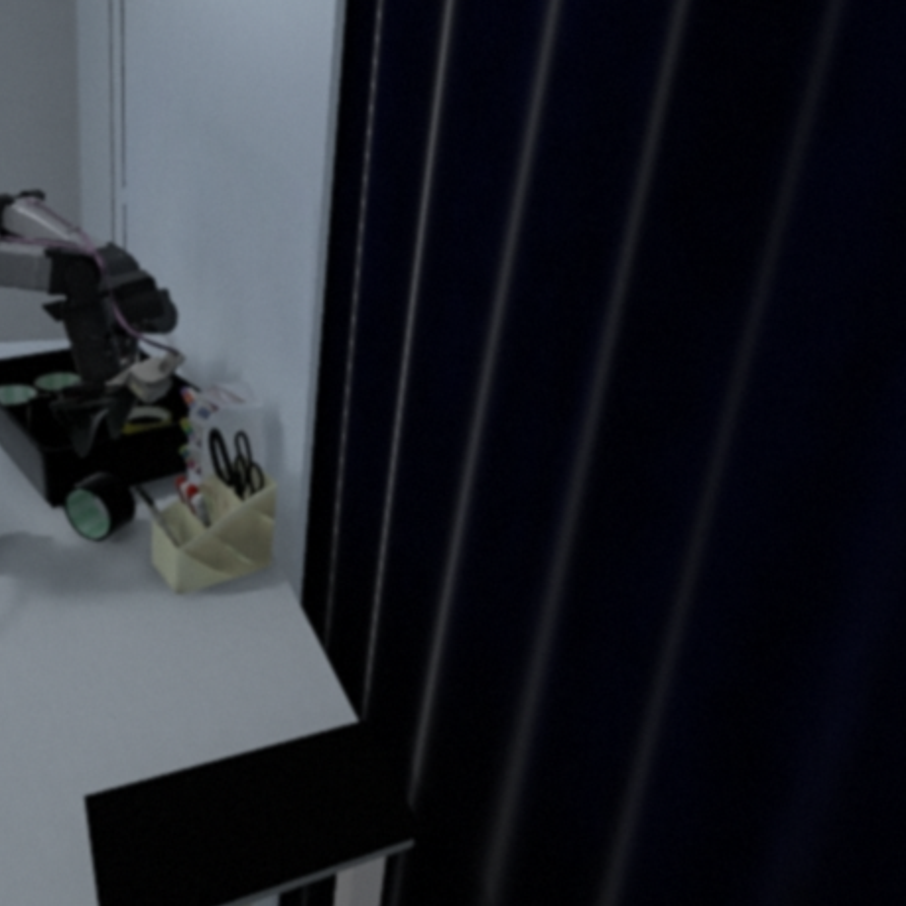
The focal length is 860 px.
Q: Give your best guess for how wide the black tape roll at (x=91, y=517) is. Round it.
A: roughly 0.1 m
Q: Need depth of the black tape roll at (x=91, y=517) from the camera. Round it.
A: roughly 1.3 m
